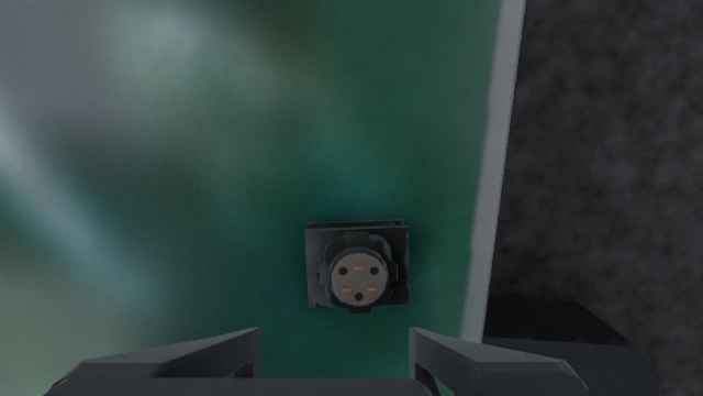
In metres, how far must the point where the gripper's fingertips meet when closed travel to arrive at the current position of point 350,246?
0.057

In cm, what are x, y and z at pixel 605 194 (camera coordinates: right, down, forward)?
(60.4, -0.9, 100.9)

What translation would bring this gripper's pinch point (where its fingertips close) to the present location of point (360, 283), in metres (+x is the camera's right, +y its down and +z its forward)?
(0.010, -0.014, 0.044)

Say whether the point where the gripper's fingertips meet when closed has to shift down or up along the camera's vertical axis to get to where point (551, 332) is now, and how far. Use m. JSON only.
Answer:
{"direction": "down", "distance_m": 0.213}

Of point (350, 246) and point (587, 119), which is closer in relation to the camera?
point (350, 246)

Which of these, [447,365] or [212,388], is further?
[447,365]

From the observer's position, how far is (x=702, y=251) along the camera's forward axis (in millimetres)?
1036

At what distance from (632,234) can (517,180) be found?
12.41 inches

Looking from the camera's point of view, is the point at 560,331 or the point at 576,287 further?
the point at 576,287

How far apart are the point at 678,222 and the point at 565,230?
0.274m

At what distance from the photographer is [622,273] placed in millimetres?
1043

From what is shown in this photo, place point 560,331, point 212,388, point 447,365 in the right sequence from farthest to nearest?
point 560,331, point 447,365, point 212,388

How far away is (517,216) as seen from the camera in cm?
101.5

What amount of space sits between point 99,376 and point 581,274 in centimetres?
115.1

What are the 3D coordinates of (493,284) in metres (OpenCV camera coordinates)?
(0.349, 0.212, 1.042)

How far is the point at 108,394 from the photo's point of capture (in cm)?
7.4

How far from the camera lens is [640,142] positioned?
3.247ft

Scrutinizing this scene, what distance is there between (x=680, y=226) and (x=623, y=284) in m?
0.192

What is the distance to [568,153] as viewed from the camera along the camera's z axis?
3.252ft

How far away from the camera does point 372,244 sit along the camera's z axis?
0.205m

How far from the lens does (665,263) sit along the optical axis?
104.0 centimetres

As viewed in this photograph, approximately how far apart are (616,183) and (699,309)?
0.400 m

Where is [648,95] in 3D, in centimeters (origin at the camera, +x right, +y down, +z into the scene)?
(67.9, -23.5, 97.2)

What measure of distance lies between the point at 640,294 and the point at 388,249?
111.9 cm

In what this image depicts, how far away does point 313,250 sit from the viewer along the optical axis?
0.214m

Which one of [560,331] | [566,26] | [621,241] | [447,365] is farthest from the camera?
[621,241]

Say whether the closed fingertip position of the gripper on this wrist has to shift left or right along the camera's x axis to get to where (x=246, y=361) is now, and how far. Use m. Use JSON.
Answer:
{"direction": "left", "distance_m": 0.027}
